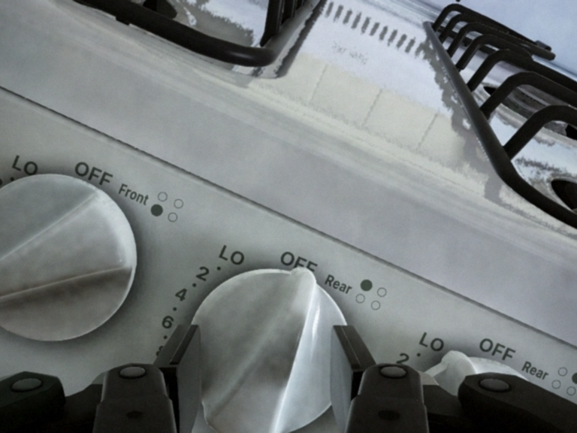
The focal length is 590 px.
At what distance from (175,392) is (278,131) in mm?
89

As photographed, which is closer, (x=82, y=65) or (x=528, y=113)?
(x=82, y=65)

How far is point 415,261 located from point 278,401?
62 mm

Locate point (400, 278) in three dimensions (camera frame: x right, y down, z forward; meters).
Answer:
(0.036, 0.020, 0.191)

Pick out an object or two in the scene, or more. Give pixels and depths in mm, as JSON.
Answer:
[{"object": "knob", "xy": [68, 261], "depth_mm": 159}]

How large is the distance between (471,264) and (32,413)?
0.445 ft

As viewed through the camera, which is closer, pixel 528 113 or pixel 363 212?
pixel 363 212

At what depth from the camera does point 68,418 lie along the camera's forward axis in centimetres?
10.7

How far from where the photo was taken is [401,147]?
0.685ft

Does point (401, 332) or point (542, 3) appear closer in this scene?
point (401, 332)

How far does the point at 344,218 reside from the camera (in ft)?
0.61

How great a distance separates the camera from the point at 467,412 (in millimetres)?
109

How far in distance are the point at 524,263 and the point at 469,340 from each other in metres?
0.03

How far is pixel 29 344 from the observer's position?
0.615 feet

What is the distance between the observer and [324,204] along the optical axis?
0.608ft

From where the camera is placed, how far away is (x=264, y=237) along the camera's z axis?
0.19 m

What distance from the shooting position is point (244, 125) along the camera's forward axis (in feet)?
0.60

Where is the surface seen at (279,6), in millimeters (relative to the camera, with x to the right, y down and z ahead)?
(-4, -89, 250)
